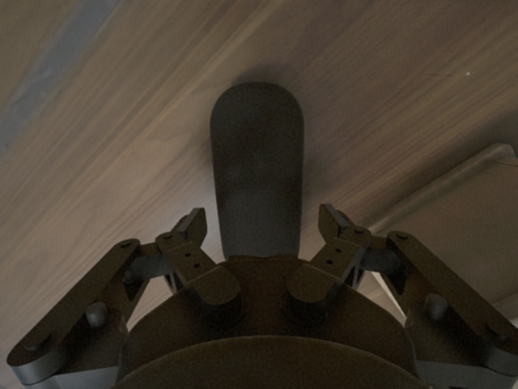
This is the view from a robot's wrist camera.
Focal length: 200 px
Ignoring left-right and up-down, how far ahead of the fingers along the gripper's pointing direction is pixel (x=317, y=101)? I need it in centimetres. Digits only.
3.5
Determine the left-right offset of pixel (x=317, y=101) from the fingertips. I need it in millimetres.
right: 45
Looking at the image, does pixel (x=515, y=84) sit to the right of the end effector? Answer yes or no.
yes
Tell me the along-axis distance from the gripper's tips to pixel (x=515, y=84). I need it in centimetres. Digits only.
3.3
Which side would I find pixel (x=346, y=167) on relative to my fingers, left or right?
right
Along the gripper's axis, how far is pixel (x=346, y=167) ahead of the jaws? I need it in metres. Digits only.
0.034
